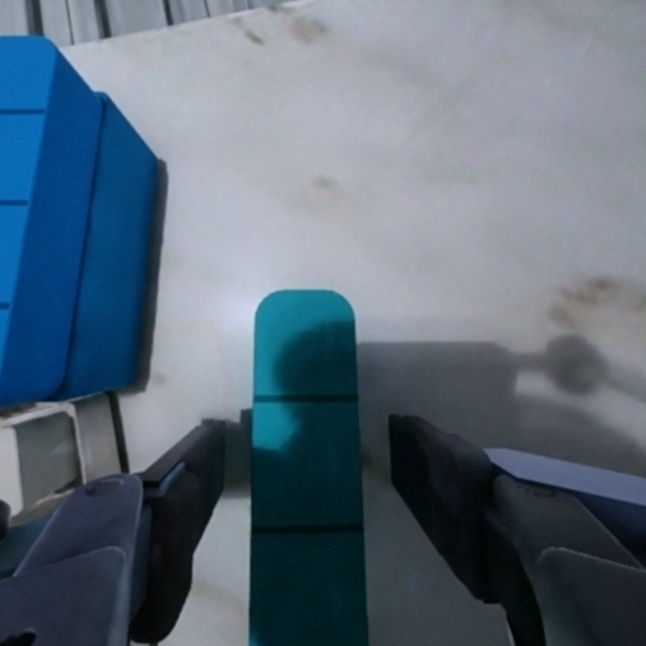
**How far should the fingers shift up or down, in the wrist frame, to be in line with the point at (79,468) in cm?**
Down 1.1 cm

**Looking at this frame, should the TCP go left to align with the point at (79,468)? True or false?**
True

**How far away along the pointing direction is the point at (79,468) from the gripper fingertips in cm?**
About 0.8 cm

